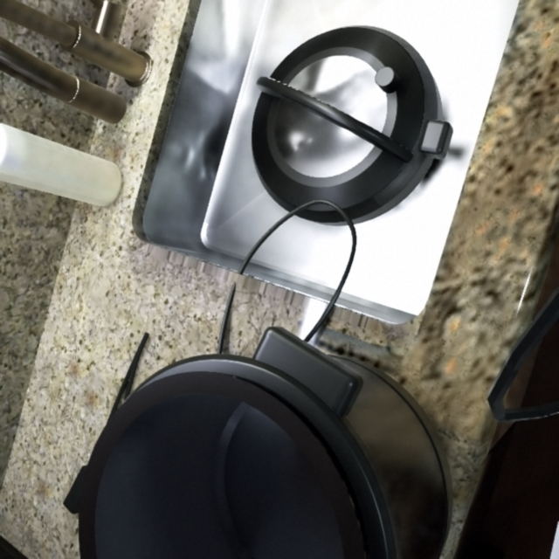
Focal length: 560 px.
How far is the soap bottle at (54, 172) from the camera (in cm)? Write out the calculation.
Real span ≈ 6.0 cm
Opposite edges: (47, 192), (64, 145)
Span in pixels = √((64 - 47)² + (192 - 145)²) = 50 px
Depth = focal length × real span / span in pixels = 560 × 6.0 / 50 = 67.2 cm
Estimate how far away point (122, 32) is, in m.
0.782
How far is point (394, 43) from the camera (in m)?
0.686
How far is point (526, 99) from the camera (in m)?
0.518
